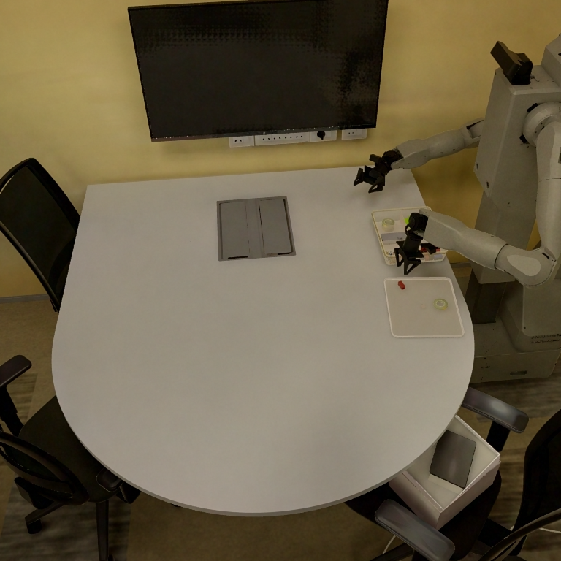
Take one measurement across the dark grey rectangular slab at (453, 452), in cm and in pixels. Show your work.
Physical size ≈ 15.5 cm
Edges: (446, 481), (459, 435)
Apparent size = √((459 − 446)² + (481 − 435)²) = 48 px
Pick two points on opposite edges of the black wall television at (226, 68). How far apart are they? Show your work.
Physical size ≈ 96.6 cm
Edges: (139, 74), (382, 60)
Apparent size = √((382 − 139)² + (74 − 60)²) = 243 px
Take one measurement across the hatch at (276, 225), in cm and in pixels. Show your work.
Physical size ≈ 10.6 cm
Edges: (262, 227), (287, 225)
Apparent size = √((287 − 262)² + (227 − 225)²) = 25 px
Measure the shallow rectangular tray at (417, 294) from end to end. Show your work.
Physical size ≈ 25.9 cm
Edges: (387, 307), (458, 307)
Apparent size = 458 − 387 = 71 px
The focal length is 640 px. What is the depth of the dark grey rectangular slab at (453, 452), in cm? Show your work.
Depth = focal length × physical size ÷ apparent size = 640 × 15.5 ÷ 48 = 206.7 cm
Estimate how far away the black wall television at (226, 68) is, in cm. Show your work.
Depth = focal length × physical size ÷ apparent size = 640 × 96.6 ÷ 243 = 254.4 cm
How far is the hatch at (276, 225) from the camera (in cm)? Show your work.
Depth = focal length × physical size ÷ apparent size = 640 × 10.6 ÷ 25 = 271.4 cm
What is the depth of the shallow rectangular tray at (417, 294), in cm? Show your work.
Depth = focal length × physical size ÷ apparent size = 640 × 25.9 ÷ 71 = 233.5 cm
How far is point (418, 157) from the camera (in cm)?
274.1
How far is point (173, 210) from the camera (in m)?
2.82
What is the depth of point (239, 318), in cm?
234.8
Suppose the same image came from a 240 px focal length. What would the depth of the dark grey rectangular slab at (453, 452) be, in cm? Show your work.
Depth = focal length × physical size ÷ apparent size = 240 × 15.5 ÷ 48 = 77.5 cm
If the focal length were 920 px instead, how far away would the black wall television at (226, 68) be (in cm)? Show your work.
Depth = focal length × physical size ÷ apparent size = 920 × 96.6 ÷ 243 = 365.7 cm
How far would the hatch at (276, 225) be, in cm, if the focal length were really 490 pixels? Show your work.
Depth = focal length × physical size ÷ apparent size = 490 × 10.6 ÷ 25 = 207.8 cm
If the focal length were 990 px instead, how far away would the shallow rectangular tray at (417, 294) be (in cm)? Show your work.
Depth = focal length × physical size ÷ apparent size = 990 × 25.9 ÷ 71 = 361.1 cm
